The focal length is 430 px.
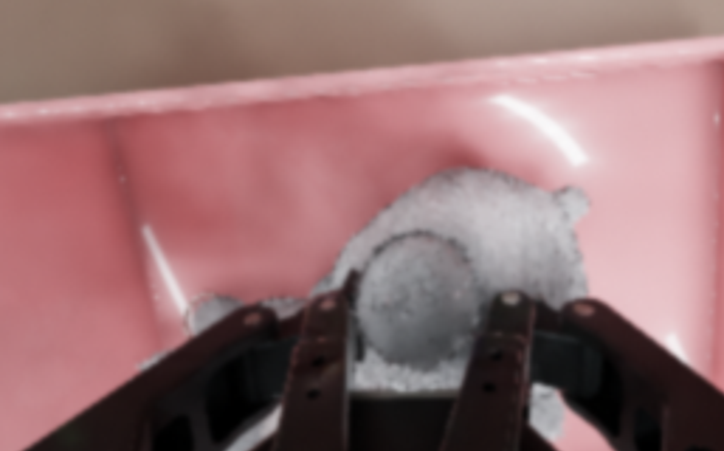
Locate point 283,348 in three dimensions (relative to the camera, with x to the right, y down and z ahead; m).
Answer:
(-0.017, 0.029, 0.127)

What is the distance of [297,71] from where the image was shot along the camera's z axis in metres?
0.208

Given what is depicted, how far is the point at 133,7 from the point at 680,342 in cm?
32.5

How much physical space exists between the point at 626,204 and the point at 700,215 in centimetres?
3.8

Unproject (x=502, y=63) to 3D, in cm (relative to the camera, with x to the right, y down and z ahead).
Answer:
(3.6, -4.1, 9.5)

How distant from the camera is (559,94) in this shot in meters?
0.179

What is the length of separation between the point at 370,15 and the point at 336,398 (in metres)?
0.165

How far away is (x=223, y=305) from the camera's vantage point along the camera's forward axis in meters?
0.242

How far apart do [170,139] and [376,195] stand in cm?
10.5

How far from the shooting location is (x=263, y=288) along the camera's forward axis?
25.1 cm

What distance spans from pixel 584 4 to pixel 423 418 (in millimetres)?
181

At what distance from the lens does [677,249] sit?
0.195m

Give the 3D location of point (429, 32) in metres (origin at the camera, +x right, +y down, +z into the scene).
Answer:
(0.034, -0.092, 0.187)

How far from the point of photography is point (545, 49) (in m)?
0.177

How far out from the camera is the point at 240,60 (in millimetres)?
213

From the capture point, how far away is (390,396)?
0.100 metres

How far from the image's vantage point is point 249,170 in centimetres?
22.7
